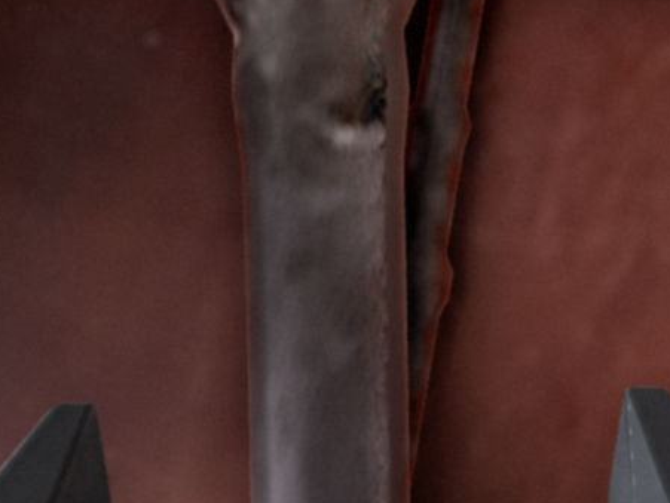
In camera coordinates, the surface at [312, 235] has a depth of 154 mm.
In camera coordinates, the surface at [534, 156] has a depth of 179 mm.
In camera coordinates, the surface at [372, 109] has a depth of 155 mm.
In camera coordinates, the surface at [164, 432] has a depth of 181 mm.
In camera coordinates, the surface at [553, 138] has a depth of 179 mm.
